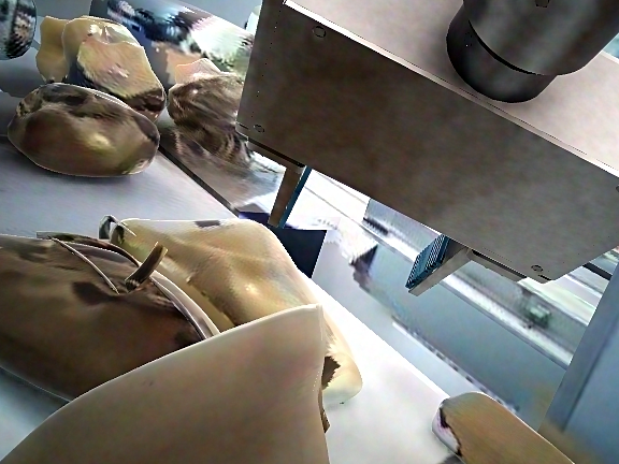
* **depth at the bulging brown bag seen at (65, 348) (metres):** 0.830
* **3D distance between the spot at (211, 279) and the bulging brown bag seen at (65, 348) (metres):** 0.234
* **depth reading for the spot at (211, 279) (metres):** 0.996
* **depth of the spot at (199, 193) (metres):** 1.702
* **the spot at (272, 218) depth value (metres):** 0.360
